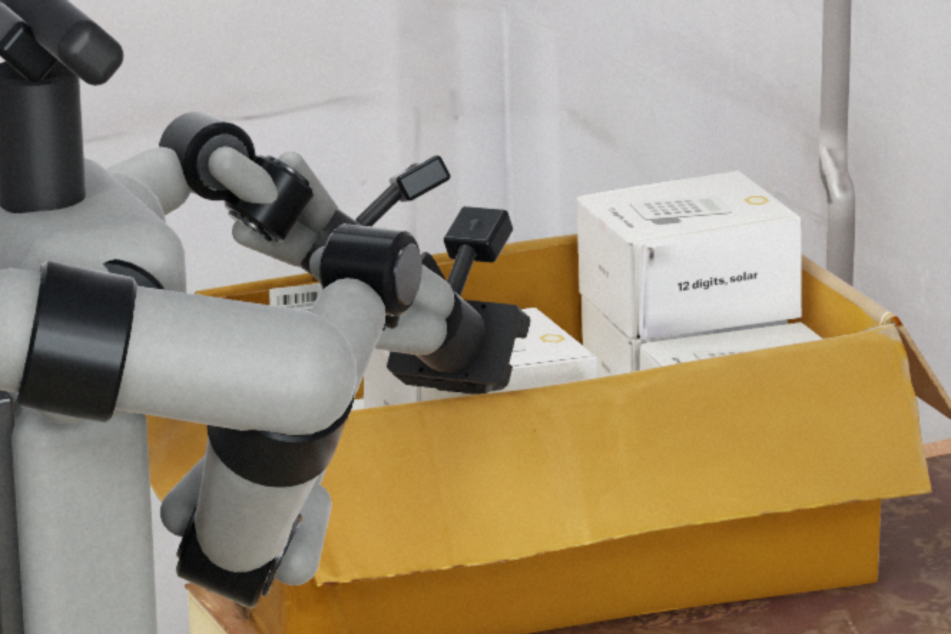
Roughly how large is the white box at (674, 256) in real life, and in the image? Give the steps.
Real size ≈ 19.6 cm
Edge pixels: (578, 270), (800, 239)
Size in pixels = sqrt((800 - 578)^2 + (270 - 239)^2) = 224 px
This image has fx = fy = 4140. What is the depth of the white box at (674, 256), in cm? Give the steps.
Depth = focal length * real size / size in pixels = 4140 * 19.6 / 224 = 362.2 cm
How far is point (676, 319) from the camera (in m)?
3.45
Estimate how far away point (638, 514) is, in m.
3.25
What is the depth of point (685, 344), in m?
3.44
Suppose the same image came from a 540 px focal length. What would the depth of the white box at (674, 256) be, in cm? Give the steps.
Depth = focal length * real size / size in pixels = 540 * 19.6 / 224 = 47.2 cm
